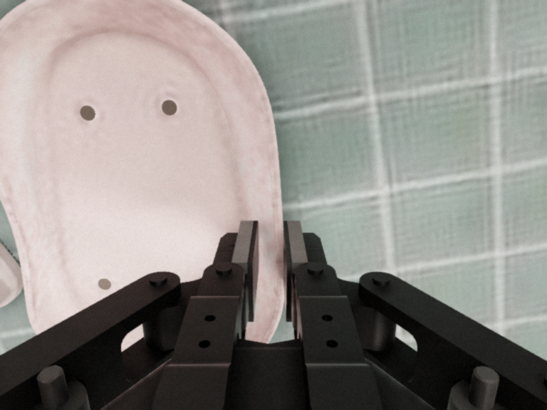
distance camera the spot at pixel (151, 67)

approx. 16.2 cm

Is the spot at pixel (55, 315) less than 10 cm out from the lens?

nope

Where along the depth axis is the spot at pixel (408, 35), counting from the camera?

approx. 16.2 cm

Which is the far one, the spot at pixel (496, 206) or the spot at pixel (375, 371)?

the spot at pixel (496, 206)

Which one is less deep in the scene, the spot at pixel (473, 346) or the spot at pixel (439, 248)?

the spot at pixel (473, 346)

